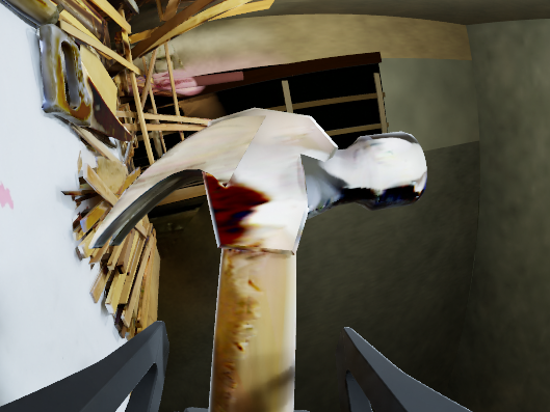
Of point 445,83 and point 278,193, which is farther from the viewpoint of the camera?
point 445,83

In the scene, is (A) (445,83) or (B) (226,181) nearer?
(B) (226,181)

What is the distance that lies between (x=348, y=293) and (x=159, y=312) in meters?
1.048

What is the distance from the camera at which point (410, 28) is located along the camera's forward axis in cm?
147.9

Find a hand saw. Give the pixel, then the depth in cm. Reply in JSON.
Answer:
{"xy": [82, 102], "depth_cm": 41.3}

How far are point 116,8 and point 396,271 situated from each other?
75.24 inches

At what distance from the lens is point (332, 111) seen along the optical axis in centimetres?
159.6

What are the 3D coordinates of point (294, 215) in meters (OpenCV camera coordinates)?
(0.006, 0.003, 0.093)

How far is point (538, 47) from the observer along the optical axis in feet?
3.774

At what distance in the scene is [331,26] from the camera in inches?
53.69

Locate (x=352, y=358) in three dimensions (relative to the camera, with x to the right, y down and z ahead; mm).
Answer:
(24, 45, 85)

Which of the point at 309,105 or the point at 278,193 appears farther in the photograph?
the point at 309,105

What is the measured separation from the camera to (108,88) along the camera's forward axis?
584mm

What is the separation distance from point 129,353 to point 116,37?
34.83 inches

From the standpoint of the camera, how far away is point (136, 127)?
734 millimetres

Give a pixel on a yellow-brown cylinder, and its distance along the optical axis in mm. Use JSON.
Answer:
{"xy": [30, 9], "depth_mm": 246}

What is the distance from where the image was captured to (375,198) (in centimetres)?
9.6

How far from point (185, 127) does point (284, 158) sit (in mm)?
817

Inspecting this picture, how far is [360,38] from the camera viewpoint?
1.418 m
